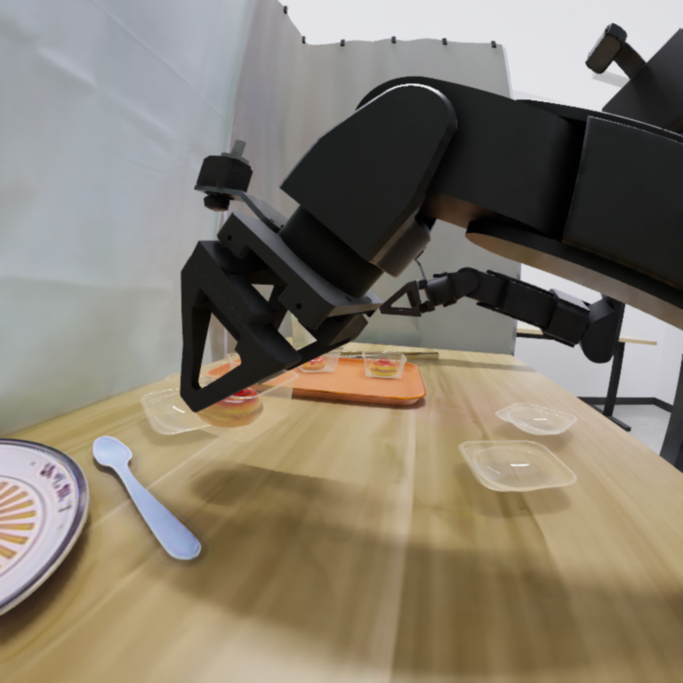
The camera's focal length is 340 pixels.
What depth would a depth sensor at the camera report for the clear container lid at pixel <496, 463>, in cm? Number only.
Answer: 23.9
What's the depth of the spot at pixel <290, 363> in this frame, in cm? Number only.
Answer: 13.8
For this photo, is the light blue plastic spoon at pixel <164, 524> or the dessert box at pixel <374, 368> closer to the camera?
Answer: light blue plastic spoon
How much distance separates the camera from the spot at pixel <479, 407>, in cm? Number only.
Answer: 39.4
